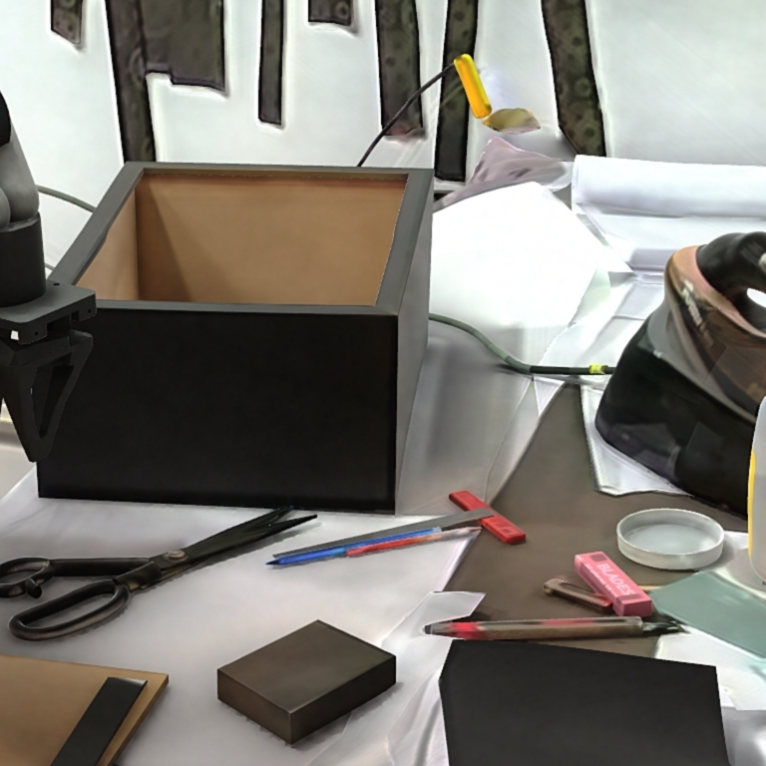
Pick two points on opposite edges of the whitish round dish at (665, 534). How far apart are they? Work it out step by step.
Physical size ≈ 7.2 cm
Edges: (617, 539), (723, 539)
Apparent size = 723 - 617 = 106 px
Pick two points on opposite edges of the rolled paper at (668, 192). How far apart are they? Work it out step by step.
Physical size ≈ 5.2 cm
Edges: (668, 213), (669, 162)
Apparent size = √((669 - 668)² + (213 - 162)²) = 51 px
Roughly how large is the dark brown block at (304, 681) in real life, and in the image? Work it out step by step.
Physical size ≈ 9.6 cm
Edges: (241, 713), (376, 646)
Apparent size = √((376 - 241)² + (713 - 646)²) = 151 px
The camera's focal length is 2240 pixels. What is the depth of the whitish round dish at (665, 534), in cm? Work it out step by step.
Depth = focal length × physical size / apparent size = 2240 × 7.2 / 106 = 152.2 cm
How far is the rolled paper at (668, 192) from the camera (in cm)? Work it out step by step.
Depth = focal length × physical size / apparent size = 2240 × 5.2 / 51 = 228.4 cm
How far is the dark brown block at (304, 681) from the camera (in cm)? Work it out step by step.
Depth = focal length × physical size / apparent size = 2240 × 9.6 / 151 = 142.4 cm
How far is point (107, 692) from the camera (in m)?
1.34
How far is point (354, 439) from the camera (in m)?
1.58
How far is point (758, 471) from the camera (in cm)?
146.9
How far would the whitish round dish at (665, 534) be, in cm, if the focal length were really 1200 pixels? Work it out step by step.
Depth = focal length × physical size / apparent size = 1200 × 7.2 / 106 = 81.5 cm
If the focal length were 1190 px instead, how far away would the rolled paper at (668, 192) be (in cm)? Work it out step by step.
Depth = focal length × physical size / apparent size = 1190 × 5.2 / 51 = 121.3 cm
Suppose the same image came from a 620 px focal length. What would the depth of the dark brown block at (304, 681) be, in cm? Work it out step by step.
Depth = focal length × physical size / apparent size = 620 × 9.6 / 151 = 39.4 cm
